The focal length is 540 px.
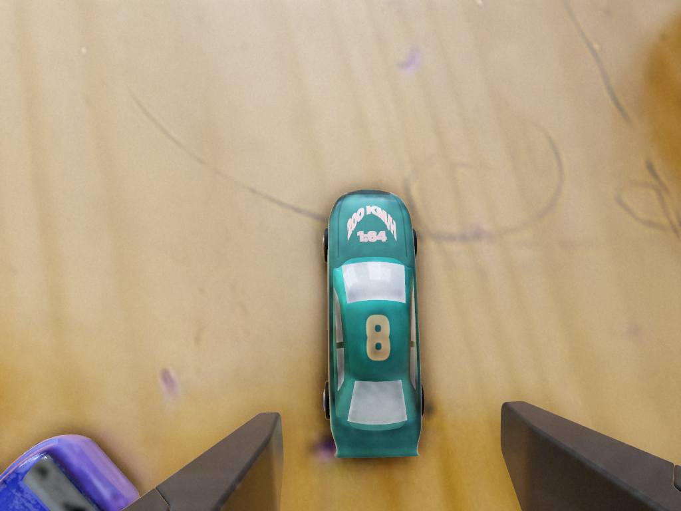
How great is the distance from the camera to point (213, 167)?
16.1cm

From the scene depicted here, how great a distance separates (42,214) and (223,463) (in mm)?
112

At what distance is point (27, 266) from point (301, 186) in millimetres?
80

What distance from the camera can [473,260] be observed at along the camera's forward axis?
0.157 m

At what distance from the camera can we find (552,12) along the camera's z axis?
177 millimetres

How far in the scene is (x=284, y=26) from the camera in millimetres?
173

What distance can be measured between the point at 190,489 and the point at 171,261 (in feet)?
0.307

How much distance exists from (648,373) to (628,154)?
6.6 centimetres

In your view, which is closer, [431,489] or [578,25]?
[431,489]

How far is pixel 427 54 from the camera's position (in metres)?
0.172

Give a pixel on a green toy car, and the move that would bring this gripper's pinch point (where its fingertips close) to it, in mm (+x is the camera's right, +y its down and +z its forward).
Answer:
[365,379], offset (-4, -5, 23)

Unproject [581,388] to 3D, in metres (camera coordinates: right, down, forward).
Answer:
(0.066, 0.036, 0.149)

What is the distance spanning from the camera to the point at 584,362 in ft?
0.494

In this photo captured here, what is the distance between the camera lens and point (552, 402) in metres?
0.148

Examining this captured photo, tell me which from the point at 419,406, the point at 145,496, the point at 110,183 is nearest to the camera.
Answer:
the point at 145,496

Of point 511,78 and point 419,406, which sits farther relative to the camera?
point 511,78

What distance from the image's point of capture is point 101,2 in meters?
0.173

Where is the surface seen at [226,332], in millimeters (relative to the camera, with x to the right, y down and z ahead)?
(-31, 21, 150)
